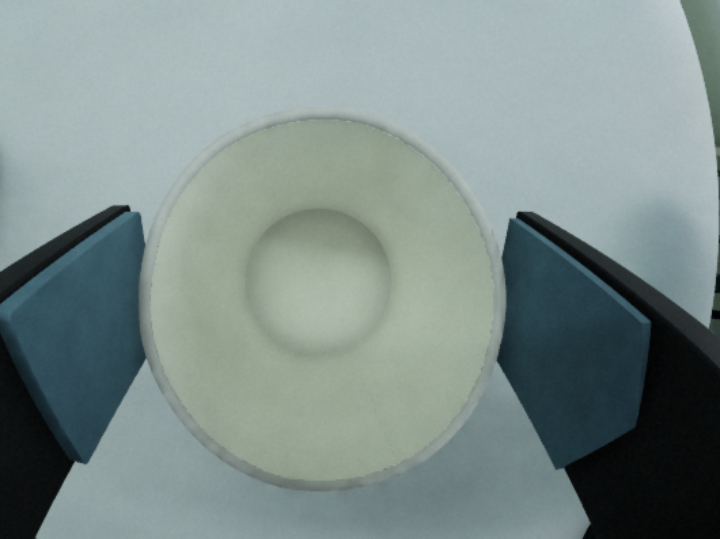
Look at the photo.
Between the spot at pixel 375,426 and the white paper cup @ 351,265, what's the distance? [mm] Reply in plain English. I get 72 millimetres.
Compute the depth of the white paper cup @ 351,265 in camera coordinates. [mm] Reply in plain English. Looks like 144 millimetres.
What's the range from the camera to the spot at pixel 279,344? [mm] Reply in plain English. About 140 millimetres from the camera.
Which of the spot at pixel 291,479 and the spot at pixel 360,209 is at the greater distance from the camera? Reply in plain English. The spot at pixel 360,209, by depth.
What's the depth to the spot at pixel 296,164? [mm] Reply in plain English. 88 millimetres.
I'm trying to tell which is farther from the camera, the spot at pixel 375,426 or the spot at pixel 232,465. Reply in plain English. Farther: the spot at pixel 375,426
